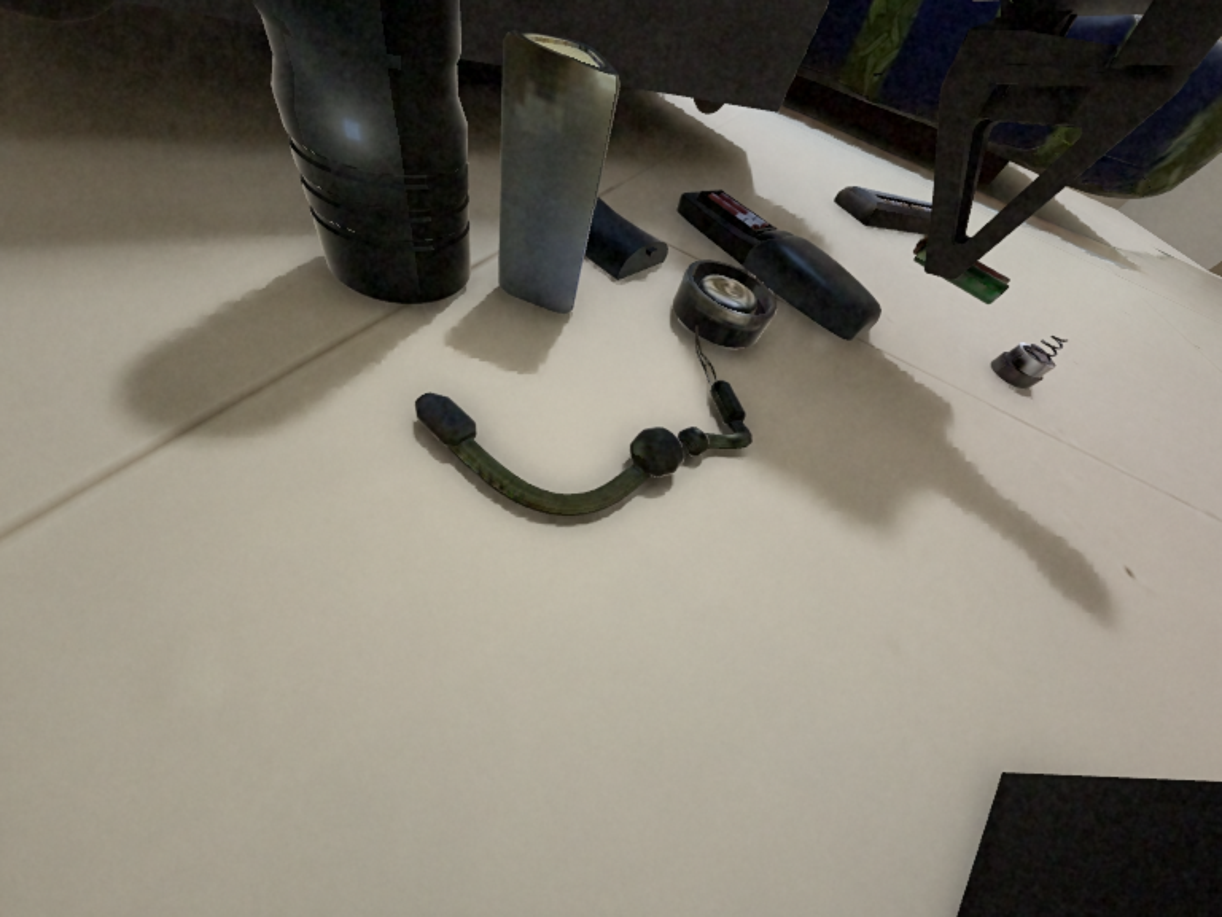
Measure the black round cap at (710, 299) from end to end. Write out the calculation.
Real size: about 4.7 cm
Edge pixels: (679, 283), (766, 327)
Apparent size = sqrt((766 - 679)^2 + (327 - 283)^2) = 97 px
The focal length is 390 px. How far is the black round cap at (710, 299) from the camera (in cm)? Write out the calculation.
Distance = focal length * real size / apparent size = 390 * 4.7 / 97 = 18.9 cm
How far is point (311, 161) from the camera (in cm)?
11.9
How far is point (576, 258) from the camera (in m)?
0.16
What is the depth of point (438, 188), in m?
0.13
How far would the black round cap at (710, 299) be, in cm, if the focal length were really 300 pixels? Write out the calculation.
Distance = focal length * real size / apparent size = 300 * 4.7 / 97 = 14.5 cm
